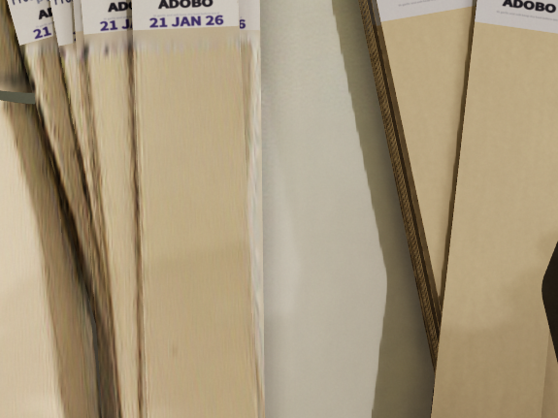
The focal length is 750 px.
Please determine how far apart the long beige strip at (515, 161) and the spot at pixel (171, 51) are. Give it in millimeters. Leave out the unit. 156
Work out how far the fanned card strips at (209, 196) is from the camera's viewpoint. Give it in millimeters. Leave out the unit. 318
What distance is the long beige strip at (515, 161) from the camera at (millimeters)? Leave out the unit. 335
Estimate the camera's range to the spot at pixel (517, 81). Give it in millimeters. Leave out the unit. 337
